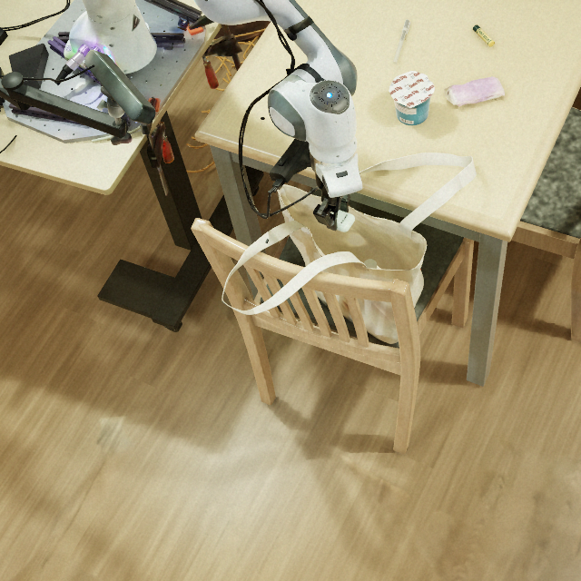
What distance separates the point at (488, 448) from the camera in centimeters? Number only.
255

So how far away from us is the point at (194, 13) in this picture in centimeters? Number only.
234

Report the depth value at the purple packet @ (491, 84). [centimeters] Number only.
216

